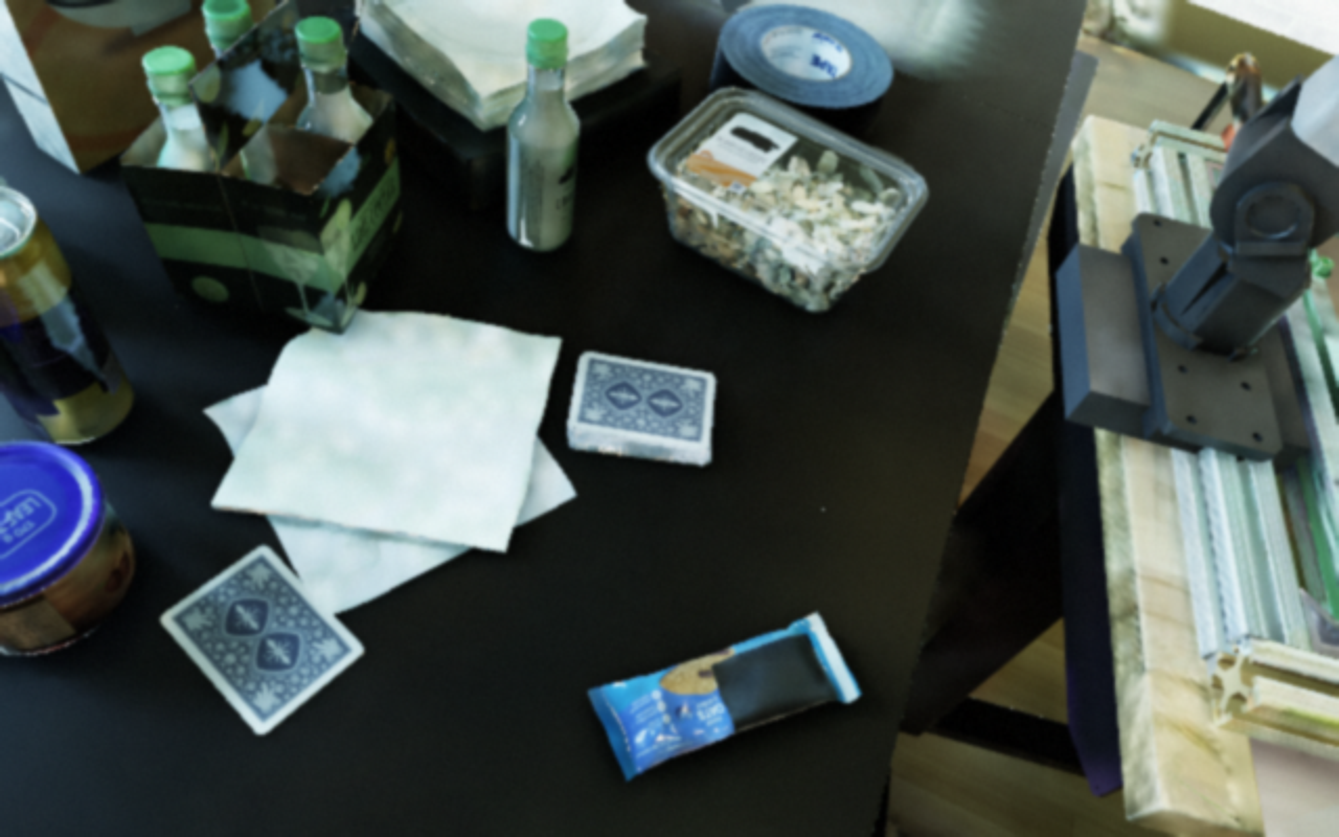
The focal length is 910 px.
Please work out how wide the white paper napkins at (440, 417) is.

16.7 cm

From where this photo was taken, how far away is the playing card at (268, 609)?

48.5 cm

